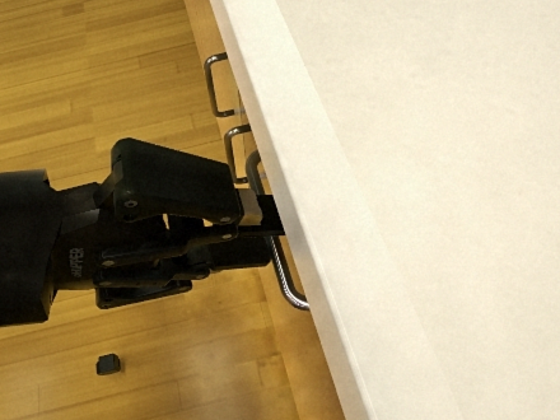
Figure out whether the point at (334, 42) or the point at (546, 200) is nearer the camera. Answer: point at (546, 200)
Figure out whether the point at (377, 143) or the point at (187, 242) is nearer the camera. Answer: point at (377, 143)
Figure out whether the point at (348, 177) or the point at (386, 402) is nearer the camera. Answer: point at (386, 402)
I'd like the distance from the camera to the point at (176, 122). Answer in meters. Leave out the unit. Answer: 1.207
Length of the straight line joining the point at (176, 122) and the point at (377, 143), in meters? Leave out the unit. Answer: 1.137
